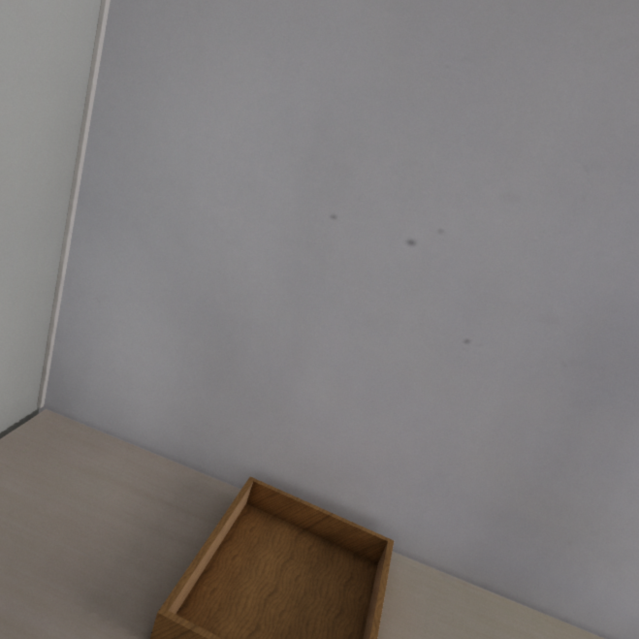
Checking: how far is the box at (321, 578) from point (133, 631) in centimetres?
Looks like 24.9 cm.
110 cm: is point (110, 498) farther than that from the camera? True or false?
False.
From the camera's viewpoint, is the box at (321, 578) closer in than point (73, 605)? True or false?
False.
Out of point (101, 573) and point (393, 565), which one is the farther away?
Point (393, 565) sits farther back.
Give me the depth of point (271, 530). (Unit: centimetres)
Its depth is about 77.3 cm.
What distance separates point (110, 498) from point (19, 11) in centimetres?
Straight line: 57.7 cm.
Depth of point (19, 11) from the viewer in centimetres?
56.7 cm from the camera.
